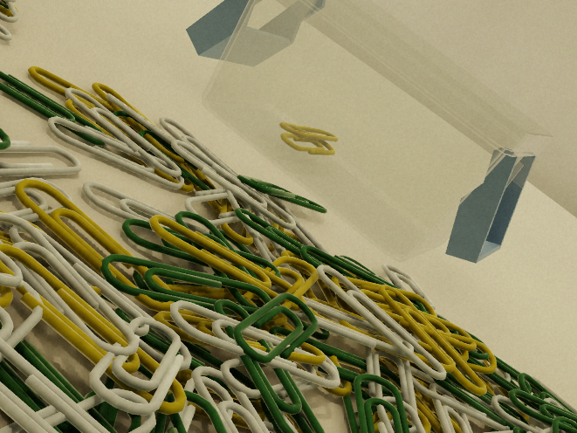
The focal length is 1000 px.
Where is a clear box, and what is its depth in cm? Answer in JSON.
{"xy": [424, 164], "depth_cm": 22.9}
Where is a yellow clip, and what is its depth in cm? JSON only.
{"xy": [75, 301], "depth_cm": 11.5}
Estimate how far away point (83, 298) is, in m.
0.118
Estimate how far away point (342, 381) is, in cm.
15.5
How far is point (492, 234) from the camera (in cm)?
26.7
